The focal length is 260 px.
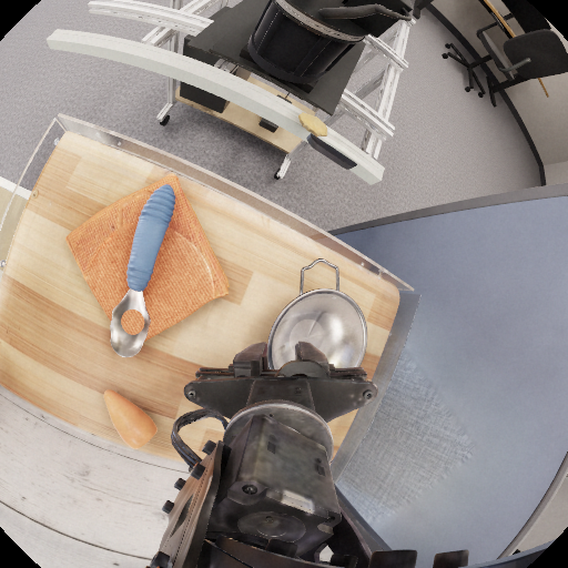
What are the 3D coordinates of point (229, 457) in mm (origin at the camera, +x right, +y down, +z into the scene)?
(-16, 51, 63)

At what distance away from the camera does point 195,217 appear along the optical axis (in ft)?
0.629

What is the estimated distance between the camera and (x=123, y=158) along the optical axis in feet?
0.553

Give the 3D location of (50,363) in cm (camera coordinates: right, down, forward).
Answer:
(-20.2, 6.9, 15.0)

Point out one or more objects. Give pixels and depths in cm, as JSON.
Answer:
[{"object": "spoon", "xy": [144, 254], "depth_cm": 16.1}, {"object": "orange folded cloth", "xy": [111, 235], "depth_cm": 16.3}, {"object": "orange carrot", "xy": [141, 425], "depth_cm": 15.9}]

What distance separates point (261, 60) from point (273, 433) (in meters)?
0.280

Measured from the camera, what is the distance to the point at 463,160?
1.310 m

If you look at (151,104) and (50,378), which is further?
(151,104)

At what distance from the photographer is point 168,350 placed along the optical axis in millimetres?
192

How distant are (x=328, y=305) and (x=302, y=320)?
0.091 feet

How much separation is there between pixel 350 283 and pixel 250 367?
0.151m

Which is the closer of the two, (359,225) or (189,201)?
(189,201)

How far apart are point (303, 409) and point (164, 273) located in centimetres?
15.2

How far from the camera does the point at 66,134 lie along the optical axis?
14.3 cm

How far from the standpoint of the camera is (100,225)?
0.158 metres

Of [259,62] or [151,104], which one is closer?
[259,62]

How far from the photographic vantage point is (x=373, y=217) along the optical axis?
1.005 m

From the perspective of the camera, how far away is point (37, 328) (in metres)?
0.145
